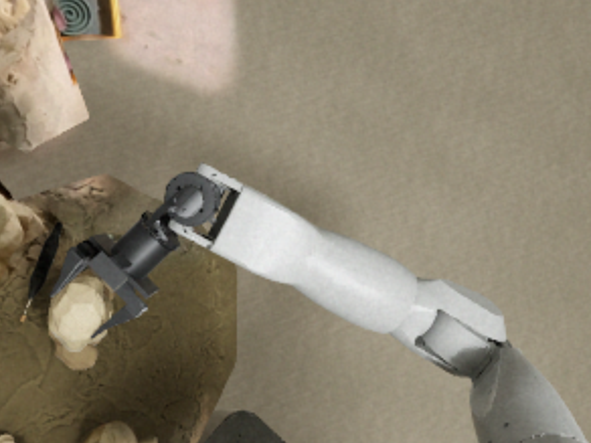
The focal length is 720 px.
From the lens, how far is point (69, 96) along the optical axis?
1405mm

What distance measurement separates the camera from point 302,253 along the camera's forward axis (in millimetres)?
917

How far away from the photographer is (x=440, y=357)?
1.028 meters

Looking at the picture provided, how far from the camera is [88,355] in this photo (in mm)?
1021

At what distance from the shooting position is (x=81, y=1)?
1.838 meters

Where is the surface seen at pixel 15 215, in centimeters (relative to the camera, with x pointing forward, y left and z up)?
(105.5, 40.8, 0.7)

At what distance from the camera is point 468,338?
97.8cm

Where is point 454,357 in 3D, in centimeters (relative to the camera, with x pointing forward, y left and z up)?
(98.8, -21.9, -18.8)

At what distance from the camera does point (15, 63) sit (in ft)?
4.286

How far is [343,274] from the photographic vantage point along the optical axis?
36.58 inches

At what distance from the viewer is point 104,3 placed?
185.4 cm

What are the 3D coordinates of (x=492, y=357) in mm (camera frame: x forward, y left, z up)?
(963, -265, -183)
